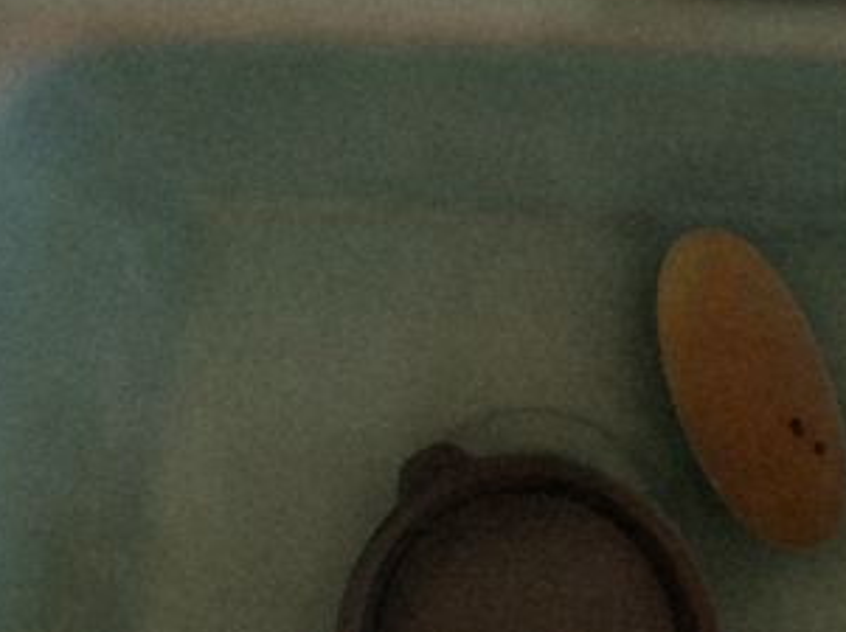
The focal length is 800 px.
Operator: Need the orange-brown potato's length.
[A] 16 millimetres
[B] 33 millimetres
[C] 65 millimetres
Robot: C
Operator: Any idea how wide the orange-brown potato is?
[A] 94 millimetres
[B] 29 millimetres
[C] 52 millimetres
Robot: B
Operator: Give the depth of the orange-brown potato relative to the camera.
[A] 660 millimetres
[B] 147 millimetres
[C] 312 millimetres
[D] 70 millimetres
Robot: B
